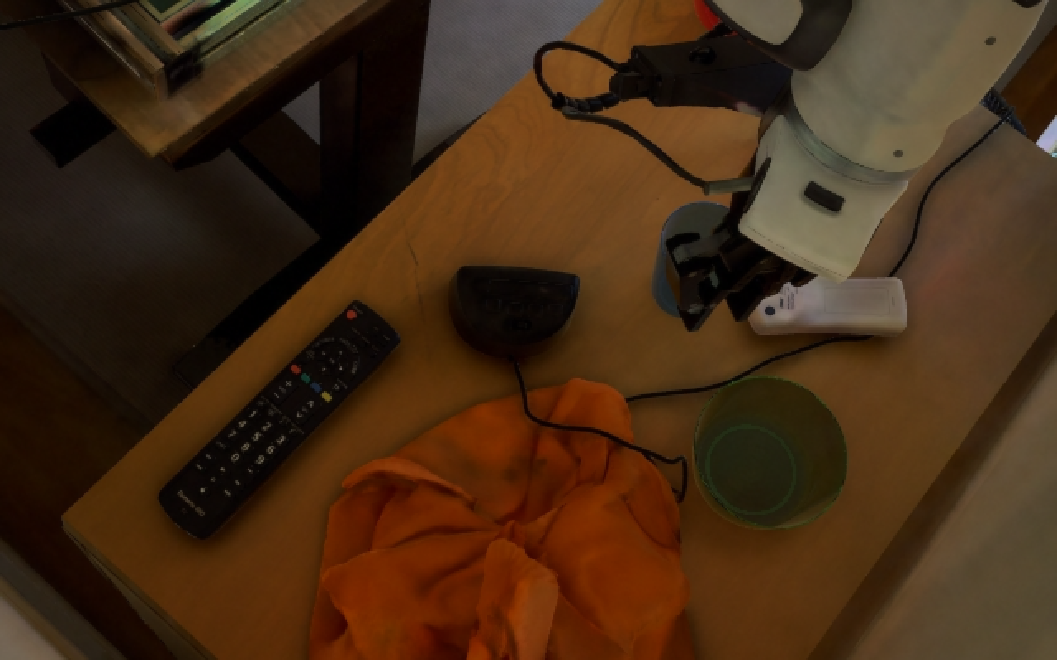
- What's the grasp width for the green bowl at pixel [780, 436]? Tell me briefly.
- Best guess: 118 mm.
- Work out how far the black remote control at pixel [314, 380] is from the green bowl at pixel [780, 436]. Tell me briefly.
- roughly 368 mm
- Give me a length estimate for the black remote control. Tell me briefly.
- 216 mm, roughly.
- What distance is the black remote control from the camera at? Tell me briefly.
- Close to 968 mm.
